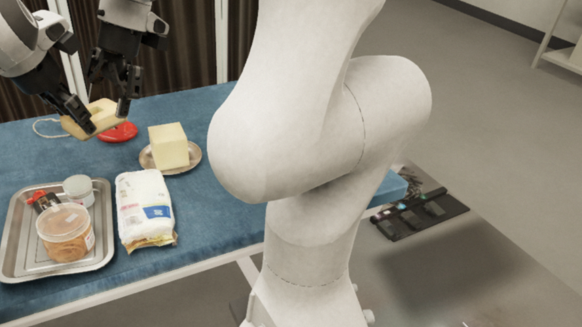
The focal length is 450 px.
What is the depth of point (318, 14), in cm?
35.0
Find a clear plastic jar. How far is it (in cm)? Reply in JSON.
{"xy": [85, 242], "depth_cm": 74.7}
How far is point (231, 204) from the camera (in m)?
0.881
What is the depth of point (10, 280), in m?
0.699
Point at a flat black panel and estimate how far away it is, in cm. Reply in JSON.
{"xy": [418, 217], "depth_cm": 196.7}
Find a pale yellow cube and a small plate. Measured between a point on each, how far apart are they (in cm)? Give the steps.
Pale yellow cube: at (165, 144), depth ≈ 92.4 cm
Small plate: at (192, 148), depth ≈ 101.8 cm
Offset in the image plane ≈ 4.4 cm
Depth offset = 101.8 − 92.4 = 9.4 cm
Total distance = √(offset in the image plane² + depth offset²) = √(4.4² + 9.4²) = 10.4 cm
